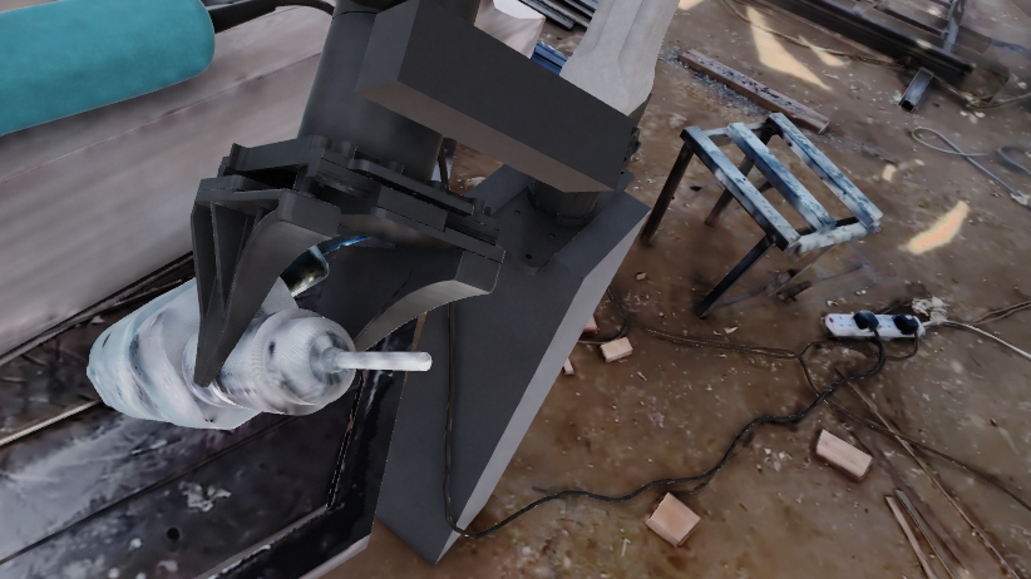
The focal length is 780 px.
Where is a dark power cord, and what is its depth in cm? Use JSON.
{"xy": [448, 459], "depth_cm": 99.6}
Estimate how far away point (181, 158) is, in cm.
54.6
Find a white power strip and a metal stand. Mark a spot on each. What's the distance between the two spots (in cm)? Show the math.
White power strip: pixel (842, 325), depth: about 171.9 cm
Metal stand: pixel (813, 212), depth: about 150.5 cm
Gap across the image: about 28.3 cm
Depth gap = 171.9 - 150.5 = 21.4 cm
Straight-line distance = sqrt(gap across the image^2 + depth gap^2) = sqrt(28.3^2 + 21.4^2) = 35.5 cm
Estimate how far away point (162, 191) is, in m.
0.556
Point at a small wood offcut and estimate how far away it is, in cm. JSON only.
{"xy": [680, 515], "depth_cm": 134.1}
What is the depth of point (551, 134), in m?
0.243
